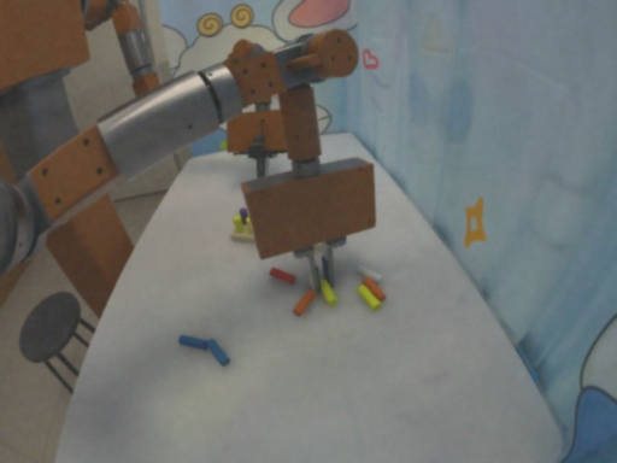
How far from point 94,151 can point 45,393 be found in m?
1.630

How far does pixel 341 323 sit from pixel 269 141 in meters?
0.403

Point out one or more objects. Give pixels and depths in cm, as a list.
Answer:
- loose yellow peg [363,291]: 39.8 cm
- blue peg [189,341]: 34.9 cm
- orange peg [303,308]: 38.6 cm

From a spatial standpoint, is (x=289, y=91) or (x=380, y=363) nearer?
(x=289, y=91)

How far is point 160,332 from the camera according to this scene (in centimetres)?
37.7

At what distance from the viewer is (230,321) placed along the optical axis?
39.0cm

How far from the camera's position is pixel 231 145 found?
61.6 cm

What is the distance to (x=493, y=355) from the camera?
299 millimetres

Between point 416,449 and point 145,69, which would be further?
point 145,69

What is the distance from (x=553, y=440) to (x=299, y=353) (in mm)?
340

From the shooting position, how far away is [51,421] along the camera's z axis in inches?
30.75

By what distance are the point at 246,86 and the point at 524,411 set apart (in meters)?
0.446

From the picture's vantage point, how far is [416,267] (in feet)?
1.445

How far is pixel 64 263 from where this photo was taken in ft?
1.554

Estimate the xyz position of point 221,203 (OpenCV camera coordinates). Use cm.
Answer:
(-20.1, -6.5, 65.3)

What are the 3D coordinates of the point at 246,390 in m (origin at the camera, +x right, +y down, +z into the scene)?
(-0.073, 0.187, 0.306)

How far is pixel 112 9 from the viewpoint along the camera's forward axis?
1.630 feet

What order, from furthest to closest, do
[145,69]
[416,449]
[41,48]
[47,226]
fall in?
[145,69] > [41,48] > [416,449] > [47,226]
